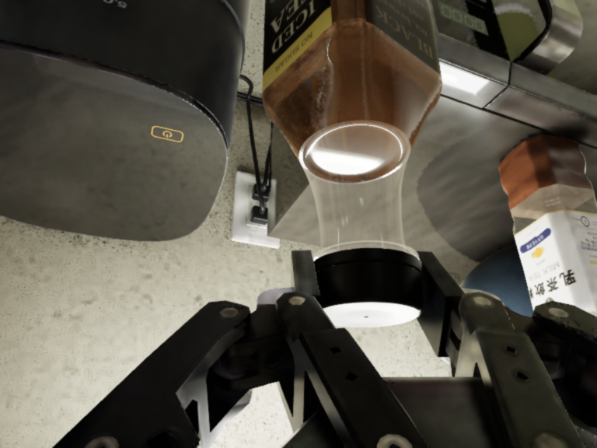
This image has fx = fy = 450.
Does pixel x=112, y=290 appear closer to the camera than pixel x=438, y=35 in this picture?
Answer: No.
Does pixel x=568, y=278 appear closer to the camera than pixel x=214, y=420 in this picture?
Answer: No.
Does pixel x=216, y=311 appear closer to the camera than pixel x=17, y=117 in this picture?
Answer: Yes.
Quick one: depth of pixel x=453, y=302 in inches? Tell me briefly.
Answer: About 5 in.
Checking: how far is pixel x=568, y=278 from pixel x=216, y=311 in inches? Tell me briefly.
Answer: approx 13 in
